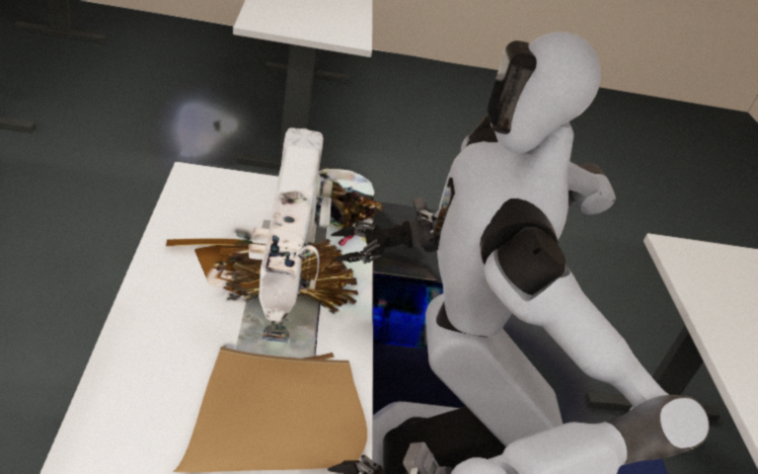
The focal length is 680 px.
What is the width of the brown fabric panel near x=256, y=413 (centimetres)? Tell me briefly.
Roughly 33 centimetres.
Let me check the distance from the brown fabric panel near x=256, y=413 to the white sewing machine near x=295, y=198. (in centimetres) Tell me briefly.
Roughly 49 centimetres in a straight line.
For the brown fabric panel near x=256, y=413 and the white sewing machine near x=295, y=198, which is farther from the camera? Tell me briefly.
The white sewing machine.
